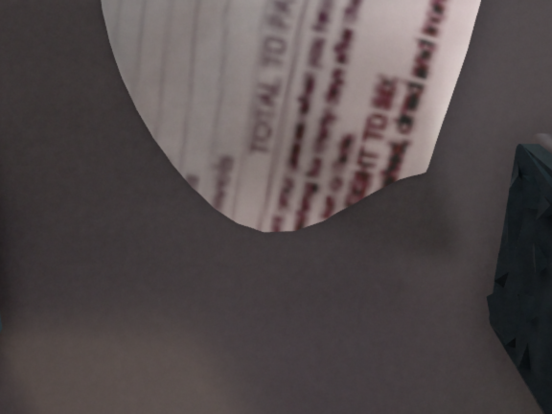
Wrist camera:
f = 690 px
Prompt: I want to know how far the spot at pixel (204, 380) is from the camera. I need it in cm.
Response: 8.6 centimeters.

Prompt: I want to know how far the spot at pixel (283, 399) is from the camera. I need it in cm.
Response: 8.7 centimeters.

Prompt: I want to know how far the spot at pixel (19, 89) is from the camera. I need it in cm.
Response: 8.5 centimeters.

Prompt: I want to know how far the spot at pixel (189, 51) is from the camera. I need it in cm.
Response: 8.5 centimeters.

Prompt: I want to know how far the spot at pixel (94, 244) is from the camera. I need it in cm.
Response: 8.5 centimeters.

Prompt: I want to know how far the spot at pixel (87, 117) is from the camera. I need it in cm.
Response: 8.6 centimeters.

